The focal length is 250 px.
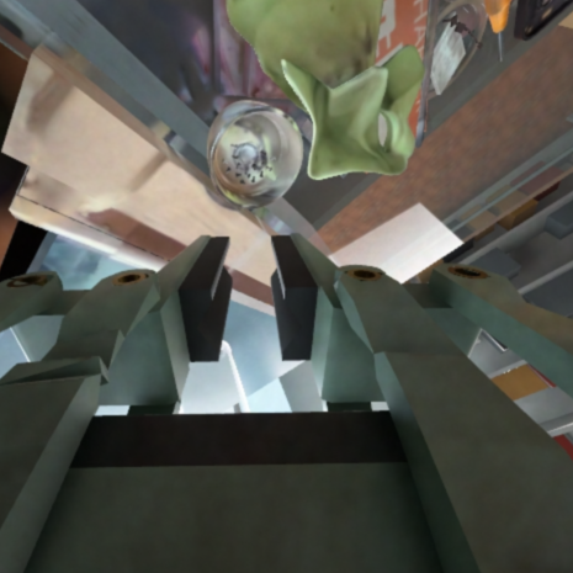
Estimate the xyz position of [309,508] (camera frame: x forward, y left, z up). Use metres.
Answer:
(0.019, -0.001, -0.017)

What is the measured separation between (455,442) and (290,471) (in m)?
0.013

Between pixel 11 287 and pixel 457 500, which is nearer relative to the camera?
pixel 457 500

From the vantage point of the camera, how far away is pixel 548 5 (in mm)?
164

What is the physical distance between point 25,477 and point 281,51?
15.2 centimetres

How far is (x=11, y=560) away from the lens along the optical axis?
12 mm

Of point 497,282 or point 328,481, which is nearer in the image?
point 328,481

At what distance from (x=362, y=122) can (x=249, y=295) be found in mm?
146

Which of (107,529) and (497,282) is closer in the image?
(107,529)

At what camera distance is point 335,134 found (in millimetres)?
145

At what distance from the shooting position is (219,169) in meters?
0.134

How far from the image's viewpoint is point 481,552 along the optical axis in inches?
0.57

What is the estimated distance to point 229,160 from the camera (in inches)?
5.24

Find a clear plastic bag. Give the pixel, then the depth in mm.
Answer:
(467, 58), 163 mm

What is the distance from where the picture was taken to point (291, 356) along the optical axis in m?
0.065

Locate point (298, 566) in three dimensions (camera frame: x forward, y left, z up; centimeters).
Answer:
(1.6, 0.0, -1.8)

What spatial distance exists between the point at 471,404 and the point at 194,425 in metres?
0.025

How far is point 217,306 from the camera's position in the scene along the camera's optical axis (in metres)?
0.076

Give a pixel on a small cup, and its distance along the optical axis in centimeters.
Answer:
(254, 123), 12.5 centimeters
